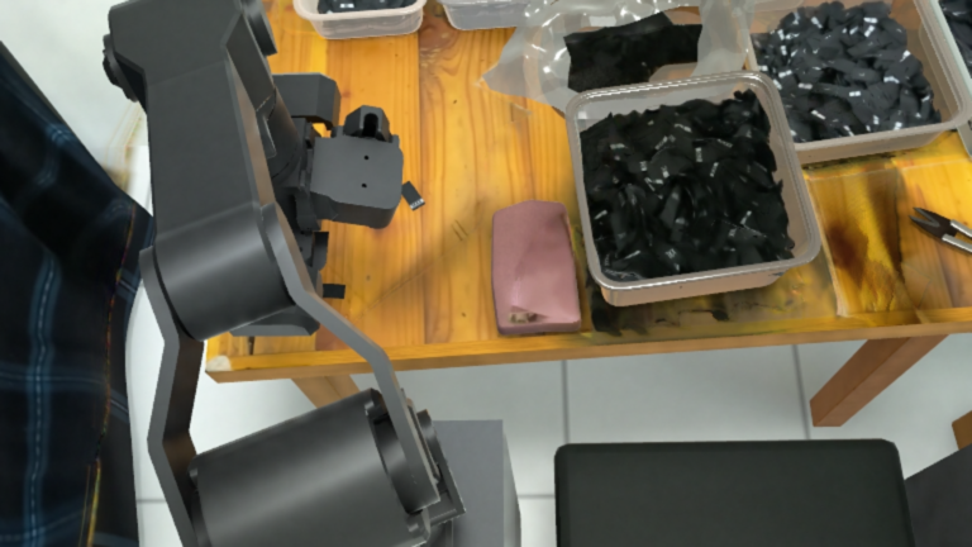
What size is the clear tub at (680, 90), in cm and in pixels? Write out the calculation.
Real size: about 16.8 cm
Edges: (578, 203), (800, 168)
Apparent size = sqrt((800 - 578)^2 + (203 - 168)^2) = 225 px
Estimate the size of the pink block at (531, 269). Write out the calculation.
Real size: about 10.9 cm
Edges: (524, 201), (539, 331)
Apparent size = sqrt((539 - 524)^2 + (331 - 201)^2) = 131 px
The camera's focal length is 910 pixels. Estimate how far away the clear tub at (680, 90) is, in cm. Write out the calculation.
Distance = focal length * real size / apparent size = 910 * 16.8 / 225 = 67.9 cm
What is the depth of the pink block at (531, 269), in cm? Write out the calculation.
Distance = focal length * real size / apparent size = 910 * 10.9 / 131 = 75.7 cm
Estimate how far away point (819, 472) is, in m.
0.855
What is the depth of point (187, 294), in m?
0.301
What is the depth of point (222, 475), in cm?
29.7
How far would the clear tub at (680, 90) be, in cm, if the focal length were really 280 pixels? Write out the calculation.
Distance = focal length * real size / apparent size = 280 * 16.8 / 225 = 20.9 cm
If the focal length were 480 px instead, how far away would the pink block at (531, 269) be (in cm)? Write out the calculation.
Distance = focal length * real size / apparent size = 480 * 10.9 / 131 = 39.9 cm
